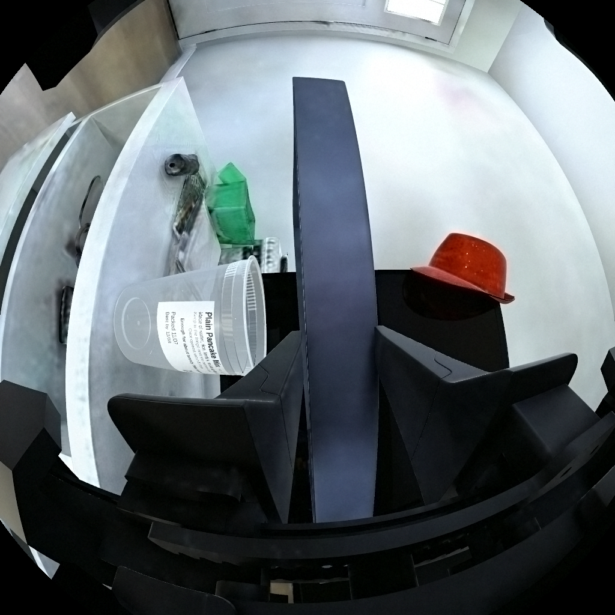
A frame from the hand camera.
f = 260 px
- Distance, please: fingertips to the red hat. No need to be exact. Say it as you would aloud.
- sixteen inches
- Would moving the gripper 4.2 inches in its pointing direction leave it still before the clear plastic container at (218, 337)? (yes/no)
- no
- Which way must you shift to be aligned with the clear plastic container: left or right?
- left
